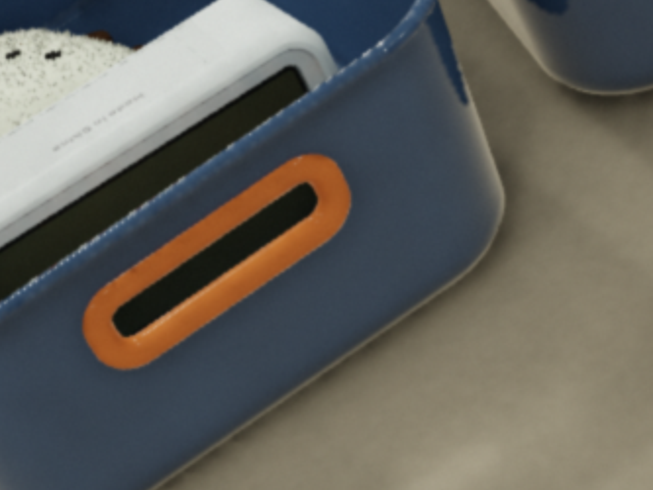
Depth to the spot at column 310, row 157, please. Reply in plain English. Depth: 54.6 cm.
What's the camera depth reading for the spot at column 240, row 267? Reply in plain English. That's 55.7 cm.
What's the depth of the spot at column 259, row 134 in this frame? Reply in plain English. It's 53.2 cm away.
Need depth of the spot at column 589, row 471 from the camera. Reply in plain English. 53.7 cm.
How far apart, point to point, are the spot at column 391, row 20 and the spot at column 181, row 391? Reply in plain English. roughly 13.7 cm
